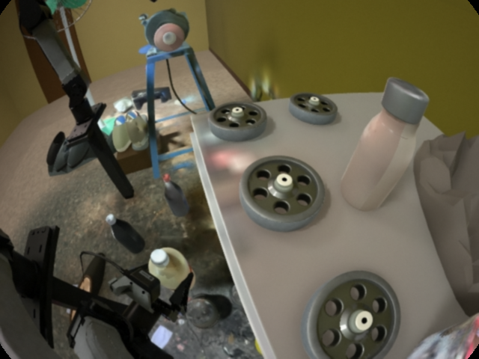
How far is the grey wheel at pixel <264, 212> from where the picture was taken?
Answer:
Around 4.3 in.
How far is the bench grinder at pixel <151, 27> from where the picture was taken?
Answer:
Around 17.6 in.
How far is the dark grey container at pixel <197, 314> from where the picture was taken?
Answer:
Around 15.9 in.
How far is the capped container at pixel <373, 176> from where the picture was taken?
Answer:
Around 3.9 in.
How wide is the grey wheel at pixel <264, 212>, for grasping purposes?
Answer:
Around 2.1 in.
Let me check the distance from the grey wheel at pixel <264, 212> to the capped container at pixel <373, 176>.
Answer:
Around 2.7 in.
